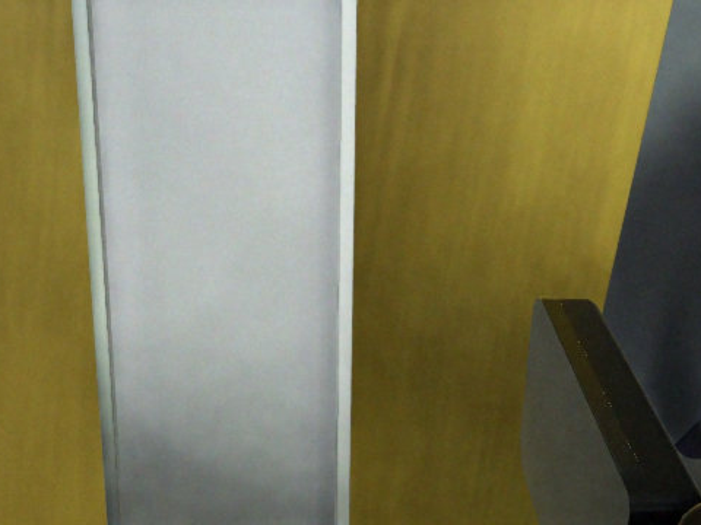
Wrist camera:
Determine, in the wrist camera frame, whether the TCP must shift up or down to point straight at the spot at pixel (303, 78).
Up

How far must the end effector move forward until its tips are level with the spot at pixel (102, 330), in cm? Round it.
Around 2 cm

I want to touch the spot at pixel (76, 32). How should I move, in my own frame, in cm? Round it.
2 cm to the left, then 3 cm up, then 2 cm forward

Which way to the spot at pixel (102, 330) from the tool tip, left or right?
Left

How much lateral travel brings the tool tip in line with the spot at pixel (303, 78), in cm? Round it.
1 cm to the right

